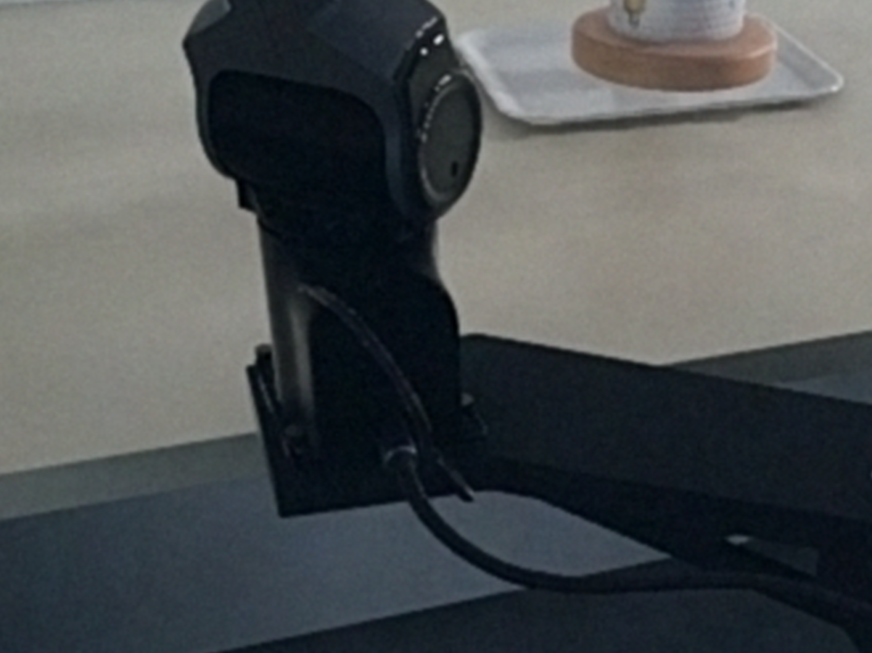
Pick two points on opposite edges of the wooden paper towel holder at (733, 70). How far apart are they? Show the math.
True size ≈ 12.5 cm
Edges: (570, 45), (774, 57)
Apparent size = √((774 − 570)² + (57 − 45)²) = 204 px
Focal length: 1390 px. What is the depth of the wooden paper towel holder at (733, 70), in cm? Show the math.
Depth = focal length × true size / apparent size = 1390 × 12.5 / 204 = 85.2 cm
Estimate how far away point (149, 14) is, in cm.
114.0
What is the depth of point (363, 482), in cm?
56.5
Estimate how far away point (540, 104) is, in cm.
99.4
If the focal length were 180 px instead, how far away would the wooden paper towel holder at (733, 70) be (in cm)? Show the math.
Depth = focal length × true size / apparent size = 180 × 12.5 / 204 = 11.0 cm
